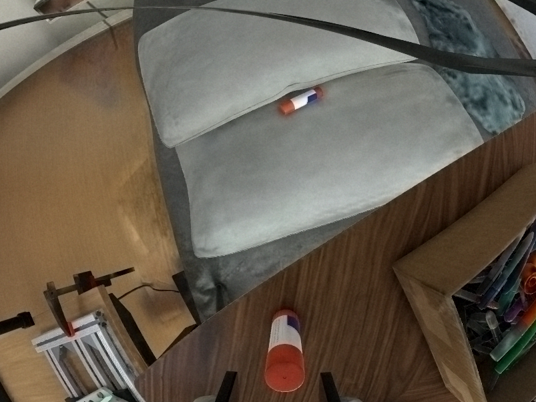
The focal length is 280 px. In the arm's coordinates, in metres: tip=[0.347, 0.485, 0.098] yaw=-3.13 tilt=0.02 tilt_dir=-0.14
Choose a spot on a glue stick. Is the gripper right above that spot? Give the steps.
Glue stick: at (286, 328)
Where the gripper would land: (279, 377)
Gap right in the image: about 0.004 m
Gap up in the image: about 0.013 m
Image right, in the arm's axes = (cos(yaw), sin(yaw)) = (cos(-3.13), sin(-3.13)) = (-1.000, -0.012)
Image up, in the arm's axes = (-sin(yaw), cos(yaw)) = (0.012, -1.000)
Move = gap right * image right + gap up * image up = 0.004 * (-1.000, -0.012) + 0.013 * (0.012, -1.000) = (-0.004, -0.013) m
New position = tip + move = (0.347, 0.485) + (-0.004, -0.013) = (0.343, 0.472) m
Distance to move = sqrt((-0.004)^2 + (-0.013)^2) = 0.014 m
Lined up (within 0.02 m)? 0.014 < 0.02, so yes
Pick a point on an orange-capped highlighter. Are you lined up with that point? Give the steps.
Orange-capped highlighter: at (530, 314)
Where the gripper would land: (279, 377)
Gap right in the image: about 0.251 m
Gap up in the image: about -0.001 m
Image right, in the arm's axes = (cos(yaw), sin(yaw)) = (cos(-3.13), sin(-3.13)) = (-1.000, -0.012)
Image up, in the arm's axes = (-sin(yaw), cos(yaw)) = (0.012, -1.000)
Move = gap right * image right + gap up * image up = 0.251 * (-1.000, -0.012) + (-0.001) * (0.012, -1.000) = (-0.251, -0.002) m
New position = tip + move = (0.347, 0.485) + (-0.251, -0.002) = (0.096, 0.483) m
Distance to move = sqrt((-0.251)^2 + (-0.002)^2) = 0.251 m
Lined up (within 0.02 m)? 0.251 >= 0.02, so no
